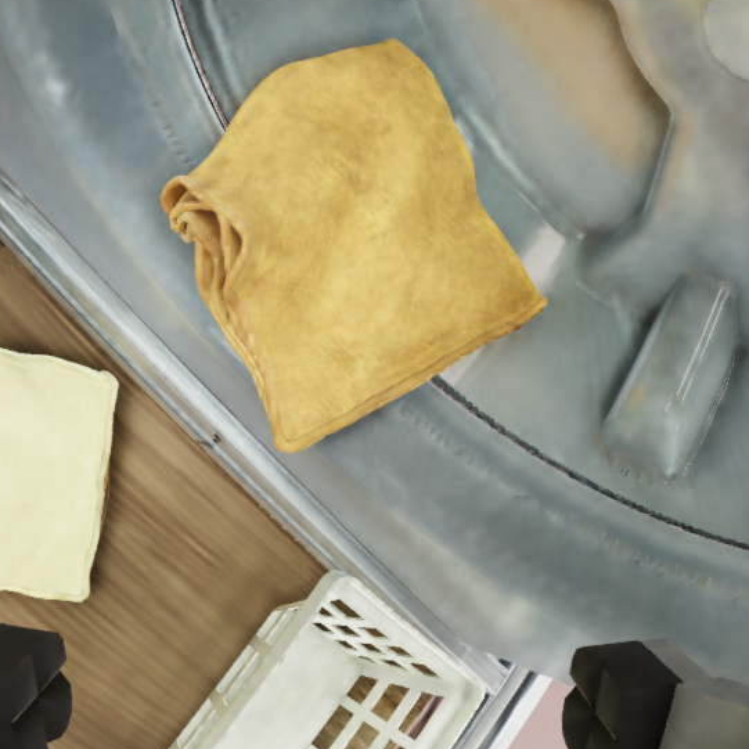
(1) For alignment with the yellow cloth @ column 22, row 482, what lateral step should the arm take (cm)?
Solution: 11.8 cm to the left.
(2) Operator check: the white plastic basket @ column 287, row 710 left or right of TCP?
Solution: Left, no doubt.
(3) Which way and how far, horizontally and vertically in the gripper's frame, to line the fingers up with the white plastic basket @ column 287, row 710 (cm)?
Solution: To center the white plastic basket @ column 287, row 710 on the tool axis, the gripper moves 2.0 cm to the left and 11.6 cm down.
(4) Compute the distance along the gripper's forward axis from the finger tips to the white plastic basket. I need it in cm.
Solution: I'd say 17.8 cm.
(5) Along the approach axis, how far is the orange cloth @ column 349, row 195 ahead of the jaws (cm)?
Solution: Approximately 7.5 cm.
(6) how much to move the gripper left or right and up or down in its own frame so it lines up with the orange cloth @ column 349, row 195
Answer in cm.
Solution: You'd move 0.6 cm to the right and 9.3 cm up.
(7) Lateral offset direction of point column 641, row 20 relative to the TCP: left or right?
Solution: Point column 641, row 20? right.
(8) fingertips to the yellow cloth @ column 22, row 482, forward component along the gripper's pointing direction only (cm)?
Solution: 12.8 cm along the approach axis.
